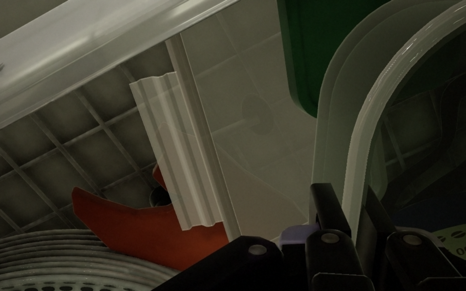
The remaining forward travel before the fingers are even with the white dish rack at 97,38 is 0.018m.
To grasp the white dish rack at 97,38, the jaws have to slide left.
In gripper coordinates, the vertical delta from the gripper's pointing axis to the white dish rack at 97,38 is 0.055m up.
